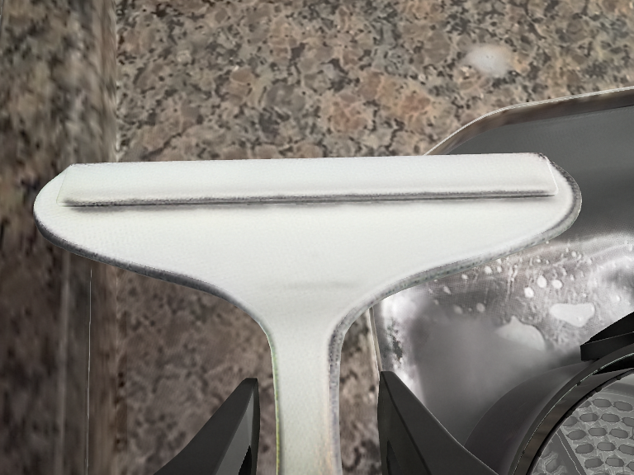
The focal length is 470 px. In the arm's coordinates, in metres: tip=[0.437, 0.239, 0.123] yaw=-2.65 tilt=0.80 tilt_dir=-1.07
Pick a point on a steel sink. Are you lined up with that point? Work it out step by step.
Steel sink: at (533, 111)
Going straight down, the gripper lands at: (320, 400)
Gap right in the picture ≈ 0.100 m
Gap up in the picture ≈ 0.128 m
Picture right, in the arm's axes = (cos(yaw), sin(yaw)) = (cos(-2.65), sin(-2.65)) = (-0.882, -0.472)
Picture up, in the arm's axes = (-sin(yaw), cos(yaw)) = (0.472, -0.882)
Move = gap right × picture right + gap up × picture up = 0.100 × (-0.882, -0.472) + 0.128 × (0.472, -0.882) = (-0.028, -0.160) m
Goal = tip + move = (0.437, 0.239) + (-0.028, -0.160) = (0.409, 0.079) m
Length of the move = √((-0.028)² + (-0.160)²) = 0.162 m
Lined up (within 0.02 m)? 0.162 ≥ 0.02, so no
